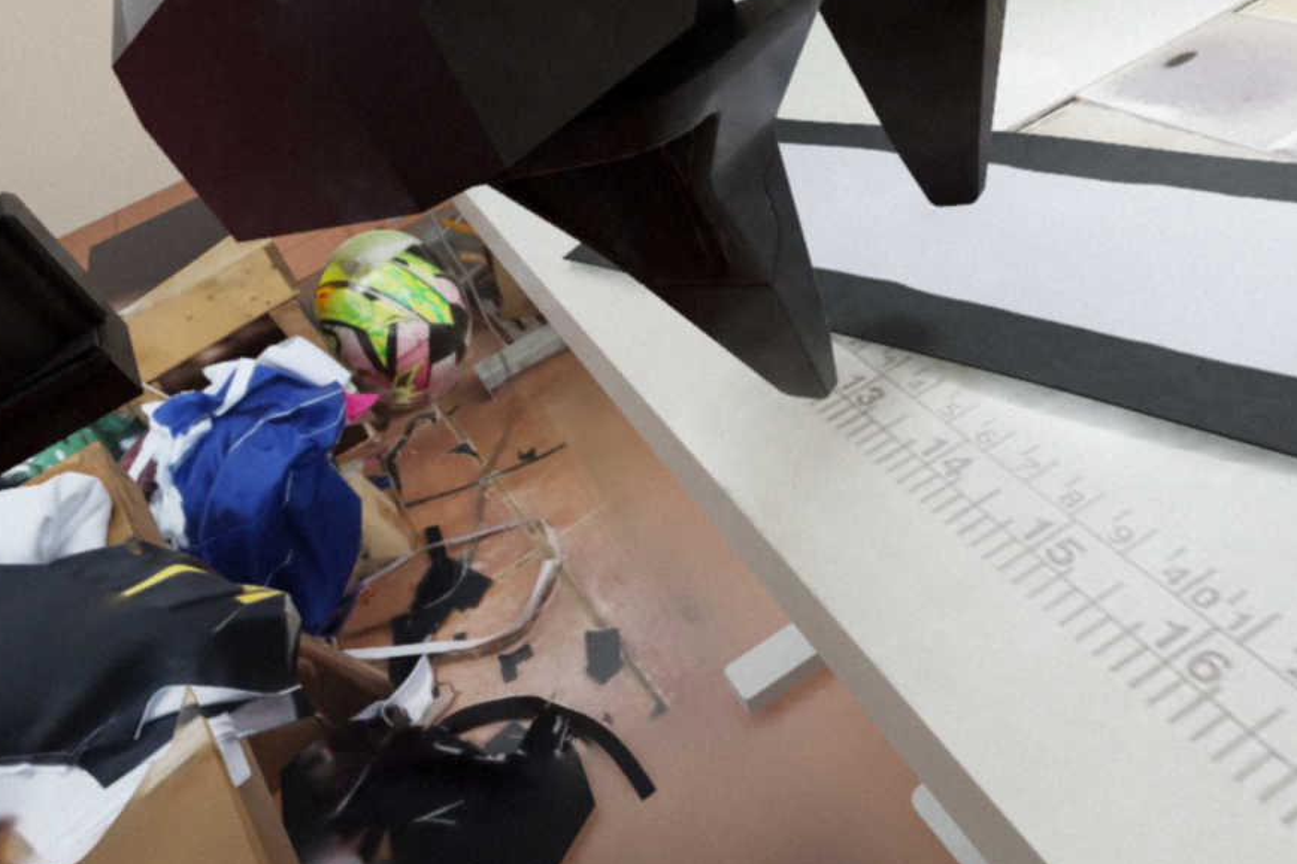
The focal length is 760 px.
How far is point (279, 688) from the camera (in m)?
0.531
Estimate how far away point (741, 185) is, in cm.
10.1
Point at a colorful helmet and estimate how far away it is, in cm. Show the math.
Pixel: (420, 343)
Edge pixels: (340, 246), (450, 378)
Size in the image = √((450 - 340)² + (378 - 246)²) = 172 px
Real size ≈ 30.1 cm
Depth = focal length · real size / size in the image = 760 · 30.1 / 172 = 133.0 cm
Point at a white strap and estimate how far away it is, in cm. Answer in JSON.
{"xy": [391, 649], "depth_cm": 104.0}
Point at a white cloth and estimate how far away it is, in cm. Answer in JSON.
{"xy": [39, 514], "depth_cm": 58.4}
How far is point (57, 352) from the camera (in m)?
0.243
